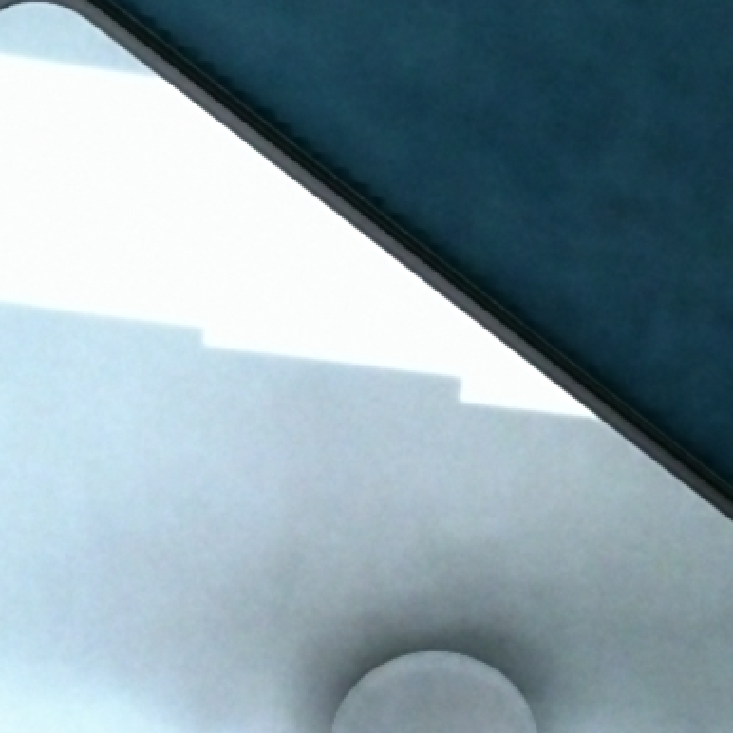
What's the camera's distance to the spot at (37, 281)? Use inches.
6.2 inches
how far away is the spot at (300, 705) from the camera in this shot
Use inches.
6.9 inches
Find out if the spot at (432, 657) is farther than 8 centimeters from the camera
yes
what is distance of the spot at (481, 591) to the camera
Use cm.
16.9 centimeters
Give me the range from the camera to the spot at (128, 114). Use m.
0.152 meters
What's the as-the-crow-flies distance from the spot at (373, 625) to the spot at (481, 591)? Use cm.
1.7 centimeters
